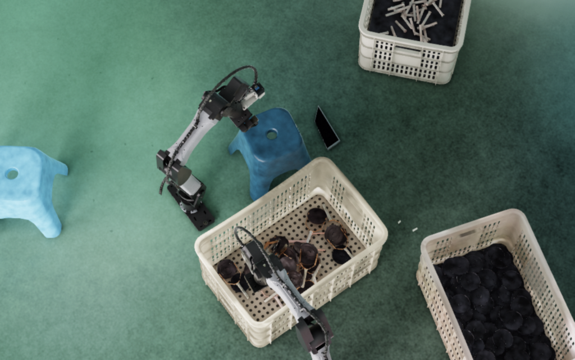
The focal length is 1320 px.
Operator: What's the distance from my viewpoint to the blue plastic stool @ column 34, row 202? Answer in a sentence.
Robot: The photo places the blue plastic stool @ column 34, row 202 at a depth of 430 centimetres.
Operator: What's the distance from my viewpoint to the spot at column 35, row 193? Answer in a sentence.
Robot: The photo places the spot at column 35, row 193 at a depth of 429 centimetres.
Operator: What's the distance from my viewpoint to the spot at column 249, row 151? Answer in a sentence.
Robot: The photo places the spot at column 249, row 151 at a depth of 437 centimetres.
